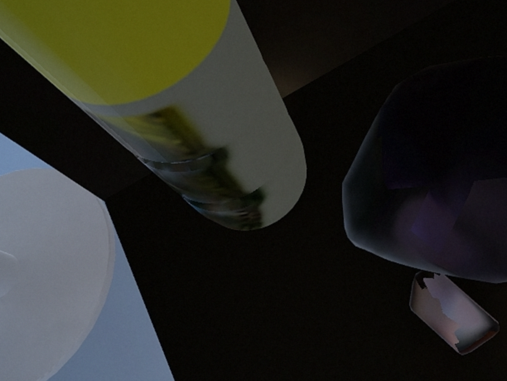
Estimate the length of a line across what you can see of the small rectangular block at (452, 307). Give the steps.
Real span ≈ 2.4 cm
Opposite edges: (433, 329), (465, 293)
Span in pixels = sqrt((465 - 433)^2 + (329 - 293)^2) = 48 px
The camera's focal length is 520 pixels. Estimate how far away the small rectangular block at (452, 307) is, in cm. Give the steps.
Distance = focal length * real span / span in pixels = 520 * 2.4 / 48 = 26.0 cm
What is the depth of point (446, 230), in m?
0.203
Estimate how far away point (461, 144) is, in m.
0.199
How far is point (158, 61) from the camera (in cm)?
16.8
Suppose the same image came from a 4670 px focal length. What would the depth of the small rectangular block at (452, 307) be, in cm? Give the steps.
Distance = focal length * real span / span in pixels = 4670 * 2.4 / 48 = 233.5 cm
